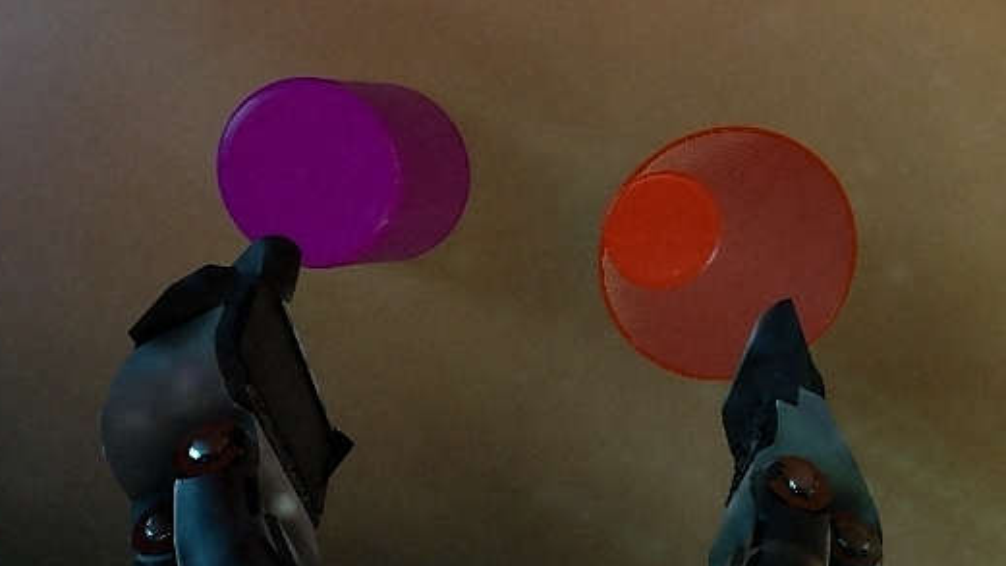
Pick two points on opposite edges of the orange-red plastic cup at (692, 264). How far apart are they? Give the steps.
Real size: about 7.8 cm
Opposite edges: (605, 303), (847, 197)
Size in the image = sqrt((847 - 605)^2 + (303 - 197)^2) = 264 px
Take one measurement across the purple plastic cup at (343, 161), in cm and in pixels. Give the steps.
Real size: about 5.3 cm
Opposite edges: (343, 81), (343, 266)
Size in the image = 266 - 81 = 185 px
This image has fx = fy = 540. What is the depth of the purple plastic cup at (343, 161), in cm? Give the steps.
Depth = focal length * real size / size in the image = 540 * 5.3 / 185 = 15.5 cm
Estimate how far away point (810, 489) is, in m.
0.077
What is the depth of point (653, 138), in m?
0.234
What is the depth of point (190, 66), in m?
0.229
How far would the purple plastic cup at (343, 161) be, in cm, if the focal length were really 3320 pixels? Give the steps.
Depth = focal length * real size / size in the image = 3320 * 5.3 / 185 = 95.1 cm
